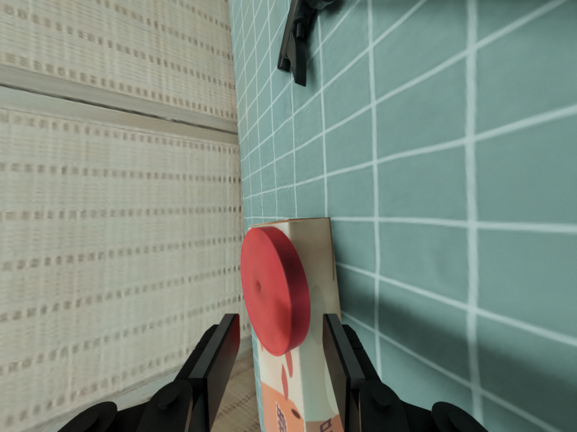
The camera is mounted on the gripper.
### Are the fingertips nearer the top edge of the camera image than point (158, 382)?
Yes.

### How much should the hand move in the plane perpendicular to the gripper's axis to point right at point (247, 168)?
Translate 2.9 inches left and 5.2 inches up.

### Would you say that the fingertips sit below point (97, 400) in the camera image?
No.

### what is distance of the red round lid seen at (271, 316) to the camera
Close to 4.9 inches.

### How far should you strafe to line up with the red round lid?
Just about 0.3 inches left.

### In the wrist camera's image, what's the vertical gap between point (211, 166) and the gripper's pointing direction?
Looks like 5.5 inches up.

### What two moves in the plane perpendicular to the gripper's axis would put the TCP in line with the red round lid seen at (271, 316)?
Go 0.3 inches left and 0.4 inches down.

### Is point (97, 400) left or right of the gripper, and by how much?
It comes to 10.7 inches left.

